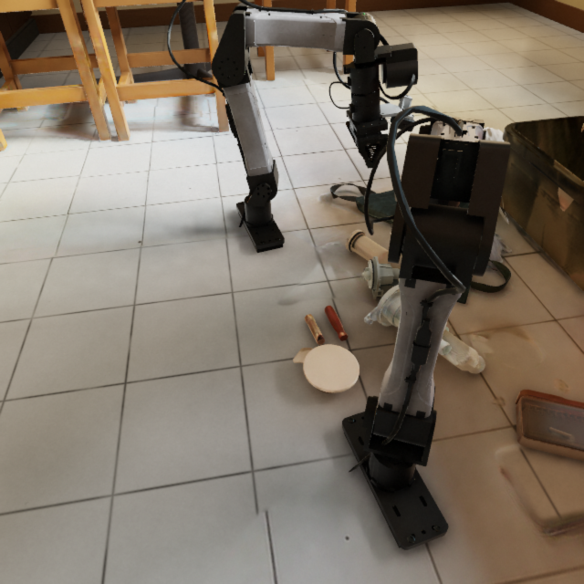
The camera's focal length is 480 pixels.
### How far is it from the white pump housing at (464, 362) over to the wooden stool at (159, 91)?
1.257 m

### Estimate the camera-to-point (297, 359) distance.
0.822 m

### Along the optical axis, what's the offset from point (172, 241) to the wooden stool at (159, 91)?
0.355 m

